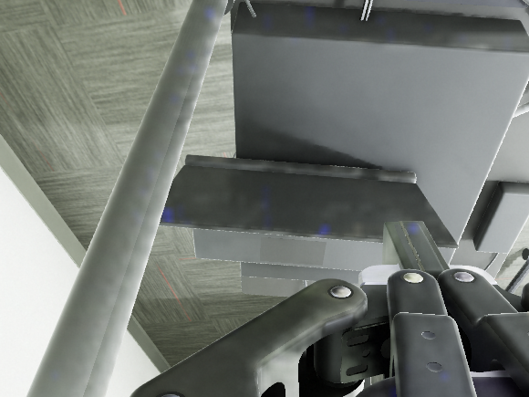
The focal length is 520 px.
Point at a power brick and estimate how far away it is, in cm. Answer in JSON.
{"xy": [506, 222], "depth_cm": 91.5}
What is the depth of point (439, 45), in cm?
62.5
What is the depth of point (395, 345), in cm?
9.5
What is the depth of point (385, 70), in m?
0.647
